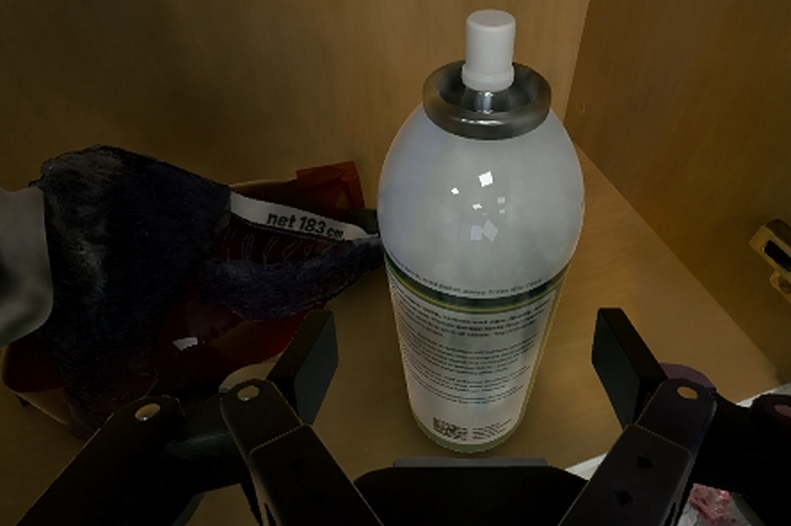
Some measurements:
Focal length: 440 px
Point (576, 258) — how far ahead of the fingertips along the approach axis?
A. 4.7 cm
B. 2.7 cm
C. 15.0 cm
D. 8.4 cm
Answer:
C. 15.0 cm
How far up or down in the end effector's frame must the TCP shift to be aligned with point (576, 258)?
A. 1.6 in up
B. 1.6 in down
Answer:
B. 1.6 in down
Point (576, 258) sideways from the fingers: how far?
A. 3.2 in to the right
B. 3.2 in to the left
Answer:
A. 3.2 in to the right
